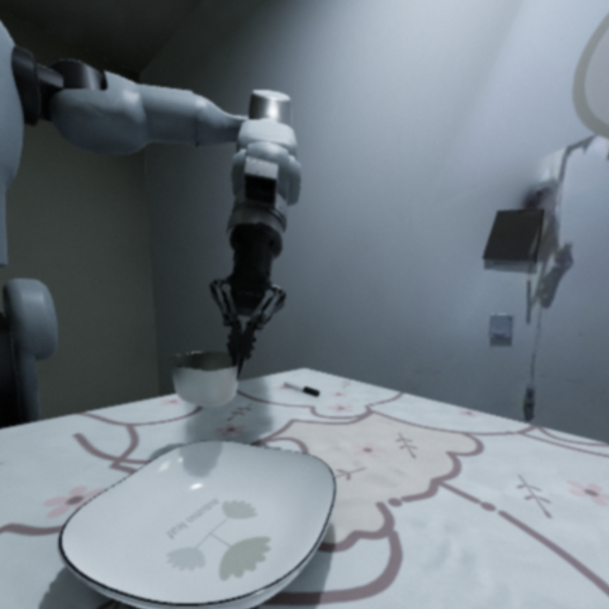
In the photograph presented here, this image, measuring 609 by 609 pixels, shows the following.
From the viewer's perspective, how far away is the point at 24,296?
0.55m

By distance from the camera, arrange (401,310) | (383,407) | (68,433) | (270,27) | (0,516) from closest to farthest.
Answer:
(0,516) < (68,433) < (383,407) < (401,310) < (270,27)

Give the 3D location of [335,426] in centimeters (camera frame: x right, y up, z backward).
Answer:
(5.1, -19.4, -47.7)

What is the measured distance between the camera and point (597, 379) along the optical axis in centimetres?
64.3

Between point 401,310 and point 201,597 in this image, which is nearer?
point 201,597

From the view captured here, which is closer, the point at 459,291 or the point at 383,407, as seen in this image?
the point at 383,407

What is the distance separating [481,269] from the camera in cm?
82.2

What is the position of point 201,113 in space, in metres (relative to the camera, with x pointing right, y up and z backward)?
(-0.191, 0.352, -0.711)

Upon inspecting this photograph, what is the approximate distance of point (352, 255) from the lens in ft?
3.66

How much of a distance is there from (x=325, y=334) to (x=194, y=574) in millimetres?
1007

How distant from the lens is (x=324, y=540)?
0.24 m

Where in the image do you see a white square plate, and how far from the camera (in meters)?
(234, 519), 0.261 meters

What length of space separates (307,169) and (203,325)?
3.341 feet

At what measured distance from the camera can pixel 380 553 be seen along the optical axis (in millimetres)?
227

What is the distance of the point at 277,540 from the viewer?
0.23 meters

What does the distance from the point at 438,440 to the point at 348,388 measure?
270 mm

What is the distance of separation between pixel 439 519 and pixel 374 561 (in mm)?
84

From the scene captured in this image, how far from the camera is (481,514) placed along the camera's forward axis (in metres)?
0.27
